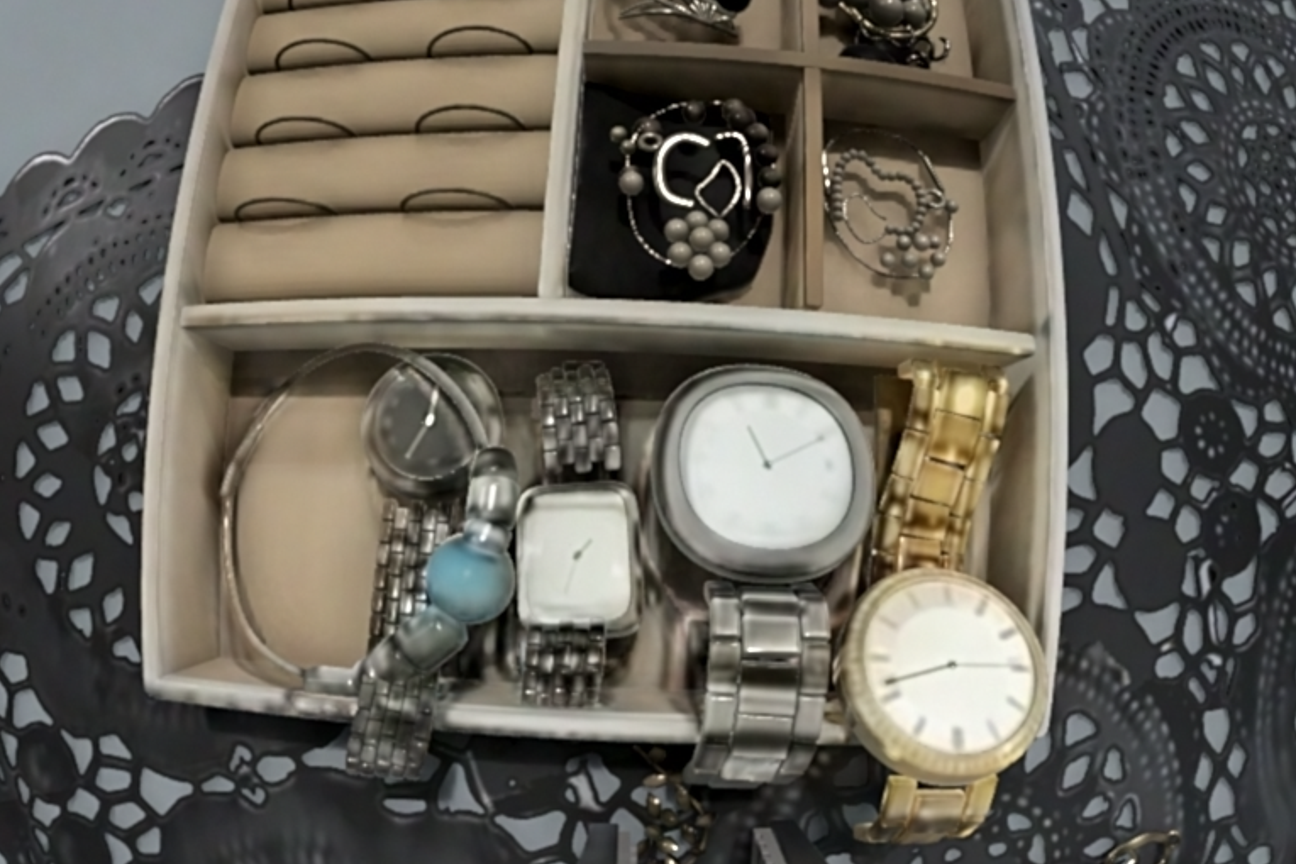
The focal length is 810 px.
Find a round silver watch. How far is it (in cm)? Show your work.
Position in the image: (731, 443)
Opposite edges: (751, 366), (795, 778)
Size in the image = √((795 − 751)² + (778 − 366)²) = 414 px
Physical size ≈ 6.7 cm
Depth = focal length × physical size ÷ size in the image = 810 × 6.7 ÷ 414 = 13.1 cm
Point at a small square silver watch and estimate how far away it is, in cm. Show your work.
Position in the image: (603, 568)
Opposite edges: (580, 361), (580, 704)
Size in the image = 704 − 361 = 343 px
Physical size ≈ 5.8 cm
Depth = focal length × physical size ÷ size in the image = 810 × 5.8 ÷ 343 = 13.7 cm
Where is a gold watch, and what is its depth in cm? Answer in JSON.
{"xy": [930, 656], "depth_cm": 11.7}
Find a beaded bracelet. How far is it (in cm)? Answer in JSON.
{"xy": [454, 583], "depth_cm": 11.5}
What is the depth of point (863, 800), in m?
0.15
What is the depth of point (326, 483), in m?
0.14
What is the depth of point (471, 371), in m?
0.14
